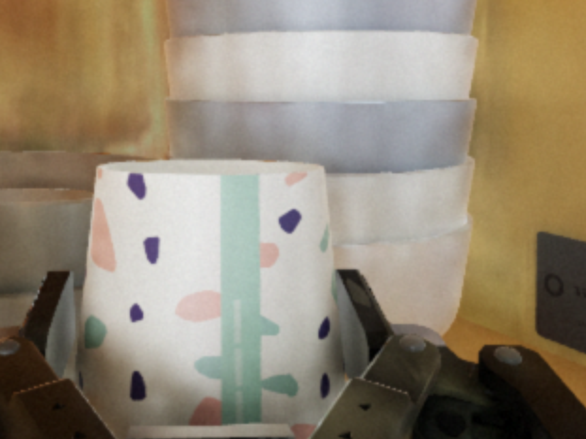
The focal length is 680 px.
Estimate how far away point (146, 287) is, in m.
0.153
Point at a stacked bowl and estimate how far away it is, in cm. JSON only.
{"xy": [195, 65], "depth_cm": 34.1}
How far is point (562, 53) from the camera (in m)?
0.351
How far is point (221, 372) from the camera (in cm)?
14.7
